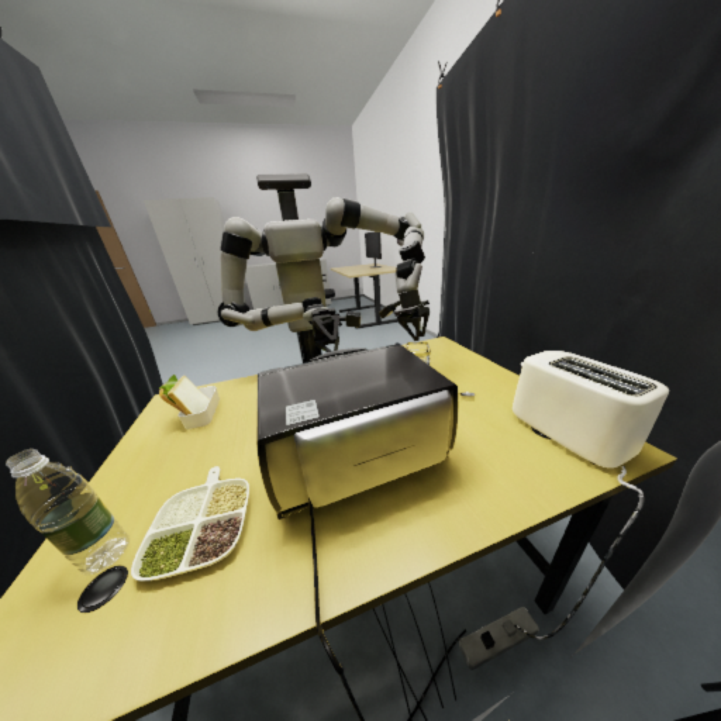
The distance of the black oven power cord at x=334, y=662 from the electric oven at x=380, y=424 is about 27.3 cm.
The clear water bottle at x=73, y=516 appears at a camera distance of 36.6 cm.
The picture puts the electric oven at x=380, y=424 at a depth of 41.2 cm.
